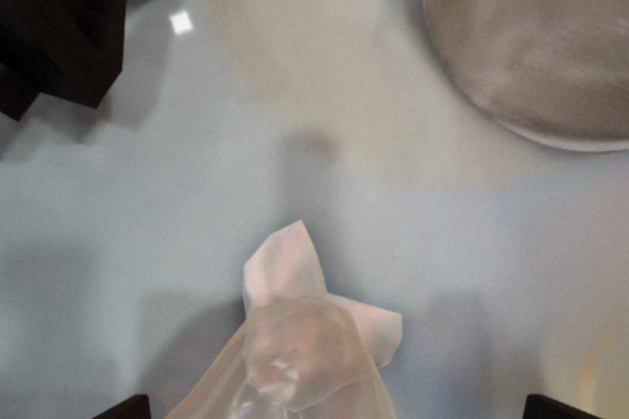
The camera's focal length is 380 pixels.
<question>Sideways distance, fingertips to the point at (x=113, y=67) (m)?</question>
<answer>0.073 left</answer>
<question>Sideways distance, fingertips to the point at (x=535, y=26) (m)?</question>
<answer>0.066 right</answer>
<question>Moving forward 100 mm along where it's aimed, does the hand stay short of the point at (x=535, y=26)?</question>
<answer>no</answer>
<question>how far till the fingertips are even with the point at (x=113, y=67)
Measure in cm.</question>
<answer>6.6</answer>
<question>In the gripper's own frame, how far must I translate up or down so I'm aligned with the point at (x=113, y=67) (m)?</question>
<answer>0.088 up</answer>
